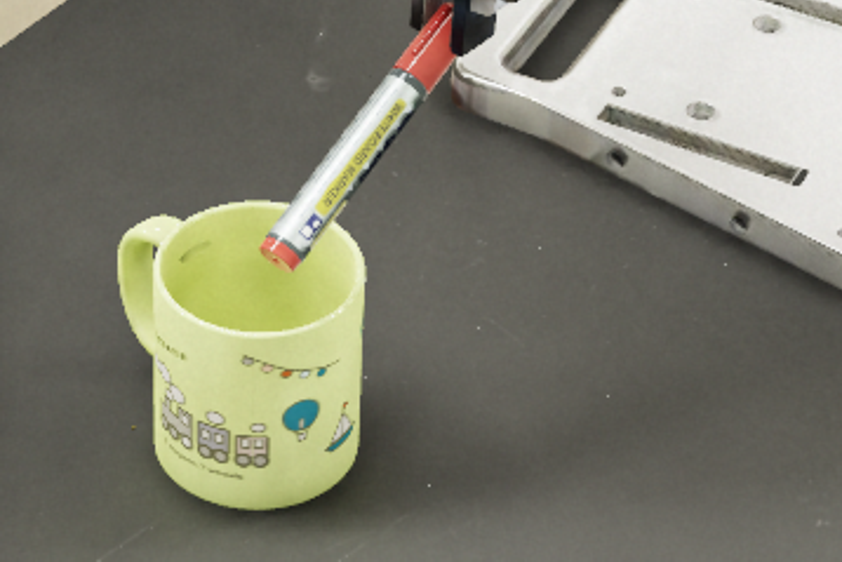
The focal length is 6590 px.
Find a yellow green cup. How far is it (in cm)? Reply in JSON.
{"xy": [288, 417], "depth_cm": 266.3}
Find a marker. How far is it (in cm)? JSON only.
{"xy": [299, 226], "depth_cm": 261.5}
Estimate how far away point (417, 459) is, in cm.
272.5
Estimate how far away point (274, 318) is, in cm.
273.5
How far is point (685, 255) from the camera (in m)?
2.841
